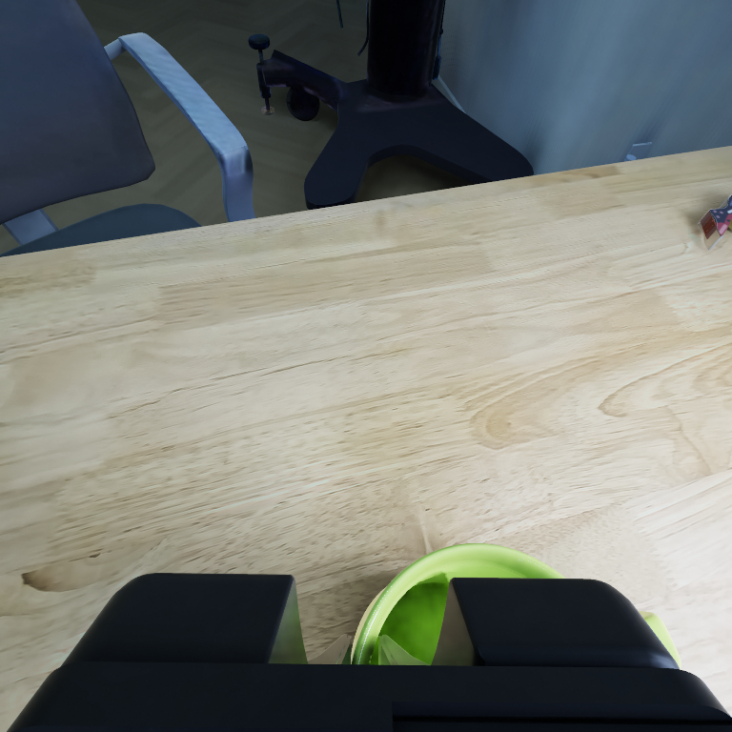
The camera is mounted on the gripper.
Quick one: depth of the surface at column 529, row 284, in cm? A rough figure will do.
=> 35 cm
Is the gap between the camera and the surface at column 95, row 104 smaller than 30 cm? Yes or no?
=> no
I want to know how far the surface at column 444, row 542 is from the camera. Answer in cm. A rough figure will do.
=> 24 cm
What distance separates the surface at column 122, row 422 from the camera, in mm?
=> 275 mm
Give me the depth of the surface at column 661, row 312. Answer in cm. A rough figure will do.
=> 34 cm
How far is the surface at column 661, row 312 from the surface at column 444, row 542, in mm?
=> 267 mm
